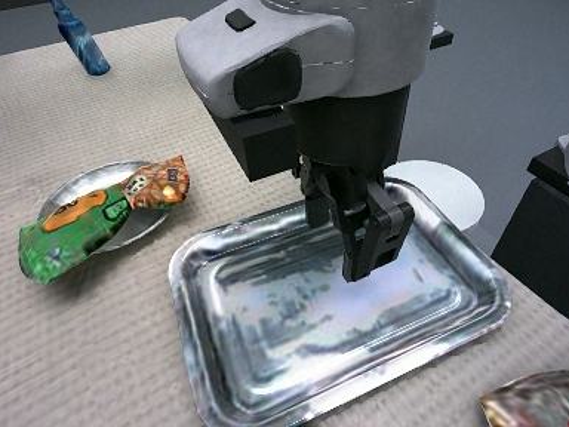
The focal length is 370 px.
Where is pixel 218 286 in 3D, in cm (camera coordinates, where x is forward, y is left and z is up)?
(34.0, 6.0, -6.7)

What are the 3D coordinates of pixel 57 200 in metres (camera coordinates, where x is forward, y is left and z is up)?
(0.425, 0.252, 0.014)

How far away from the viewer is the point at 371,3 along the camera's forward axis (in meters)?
0.14

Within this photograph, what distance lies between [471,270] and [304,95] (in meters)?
0.25

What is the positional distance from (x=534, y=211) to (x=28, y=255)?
53.3 centimetres

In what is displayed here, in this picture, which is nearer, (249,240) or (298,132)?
(298,132)

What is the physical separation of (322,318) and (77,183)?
32.9 cm

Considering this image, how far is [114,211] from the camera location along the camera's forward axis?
35.6 centimetres

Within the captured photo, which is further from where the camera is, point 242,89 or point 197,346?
point 197,346

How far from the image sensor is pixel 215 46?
16.2 centimetres

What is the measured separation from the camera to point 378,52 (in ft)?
0.53

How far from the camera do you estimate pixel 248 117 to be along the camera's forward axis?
0.17m

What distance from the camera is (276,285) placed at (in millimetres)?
336

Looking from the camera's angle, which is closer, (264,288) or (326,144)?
(326,144)

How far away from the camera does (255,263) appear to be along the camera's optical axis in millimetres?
356

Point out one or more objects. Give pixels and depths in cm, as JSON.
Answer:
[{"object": "blue bottle", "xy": [73, 34], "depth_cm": 62.4}, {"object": "green orange chip bag", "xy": [166, 187], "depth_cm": 37.9}]

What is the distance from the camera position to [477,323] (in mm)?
277

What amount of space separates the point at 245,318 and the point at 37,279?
0.17 metres
